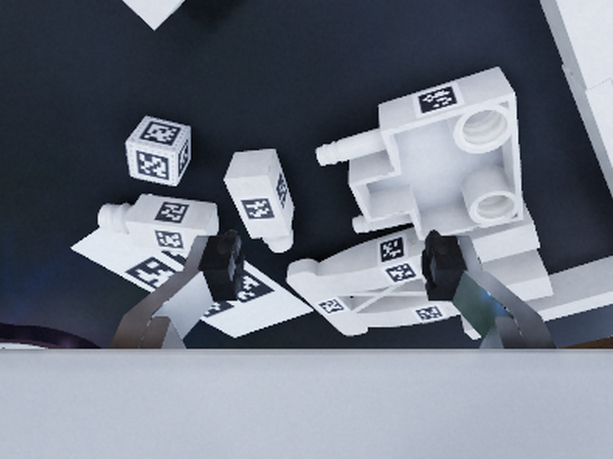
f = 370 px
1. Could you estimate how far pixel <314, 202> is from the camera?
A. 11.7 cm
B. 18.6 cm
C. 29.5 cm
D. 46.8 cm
C
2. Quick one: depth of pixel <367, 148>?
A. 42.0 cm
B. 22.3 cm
B
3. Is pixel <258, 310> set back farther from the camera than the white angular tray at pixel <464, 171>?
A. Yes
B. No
A
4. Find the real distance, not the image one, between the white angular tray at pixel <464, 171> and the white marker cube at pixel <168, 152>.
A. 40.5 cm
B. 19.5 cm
B
